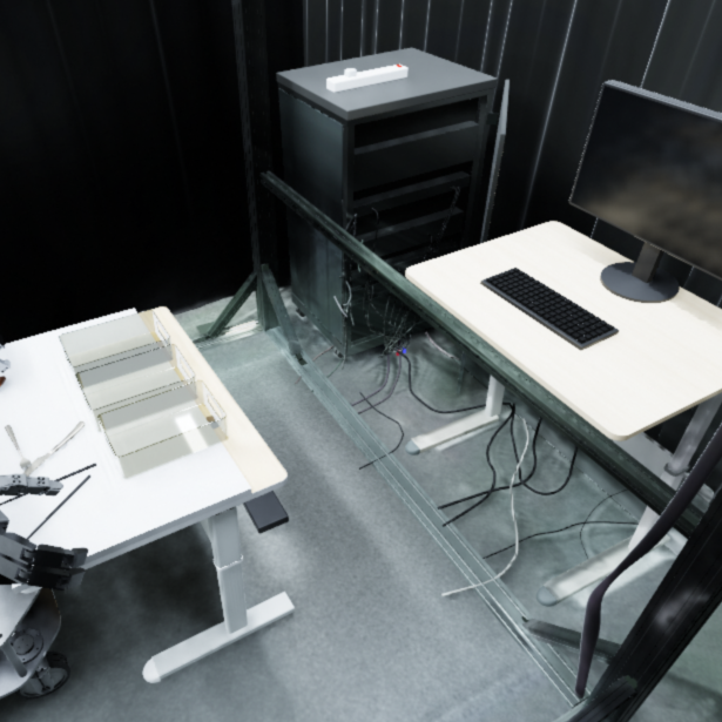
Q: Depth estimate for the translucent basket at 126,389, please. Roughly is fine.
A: approx. 155 centimeters
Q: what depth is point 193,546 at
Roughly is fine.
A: approx. 194 centimeters
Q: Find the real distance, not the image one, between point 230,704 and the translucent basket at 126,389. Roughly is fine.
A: approx. 86 centimeters
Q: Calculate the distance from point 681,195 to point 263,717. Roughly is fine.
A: approx. 163 centimeters
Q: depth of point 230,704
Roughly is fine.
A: approx. 156 centimeters
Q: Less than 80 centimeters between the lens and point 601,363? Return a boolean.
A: false
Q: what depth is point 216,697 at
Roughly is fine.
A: approx. 157 centimeters
